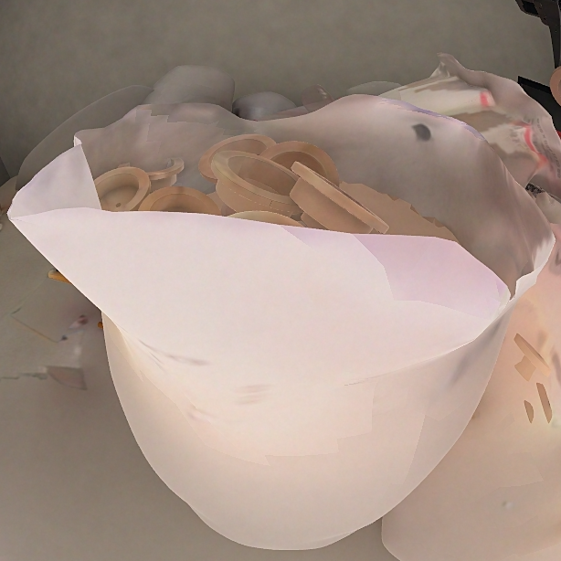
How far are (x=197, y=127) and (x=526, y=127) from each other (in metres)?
0.463

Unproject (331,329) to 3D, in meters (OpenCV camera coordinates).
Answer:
(0.013, 0.013, 0.076)

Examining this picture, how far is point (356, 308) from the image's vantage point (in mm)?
69

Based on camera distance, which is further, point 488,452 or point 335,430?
point 488,452

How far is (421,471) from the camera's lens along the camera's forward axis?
17.9cm

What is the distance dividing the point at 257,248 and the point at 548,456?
25.6cm

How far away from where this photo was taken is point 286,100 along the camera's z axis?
4.880 feet

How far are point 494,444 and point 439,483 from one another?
0.354 ft

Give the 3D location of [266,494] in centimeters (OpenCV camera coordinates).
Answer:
(-0.9, 16.9, 18.9)

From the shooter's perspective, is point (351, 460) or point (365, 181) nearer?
point (351, 460)

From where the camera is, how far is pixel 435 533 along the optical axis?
23.2 cm

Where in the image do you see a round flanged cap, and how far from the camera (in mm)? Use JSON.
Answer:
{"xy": [315, 198], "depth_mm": 175}

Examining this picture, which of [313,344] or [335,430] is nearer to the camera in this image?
[313,344]

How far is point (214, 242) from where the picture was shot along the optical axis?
64mm

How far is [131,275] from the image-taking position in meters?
0.077

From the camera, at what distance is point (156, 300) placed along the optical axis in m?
0.082

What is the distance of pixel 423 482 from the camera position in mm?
287

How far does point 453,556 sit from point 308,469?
0.935 ft
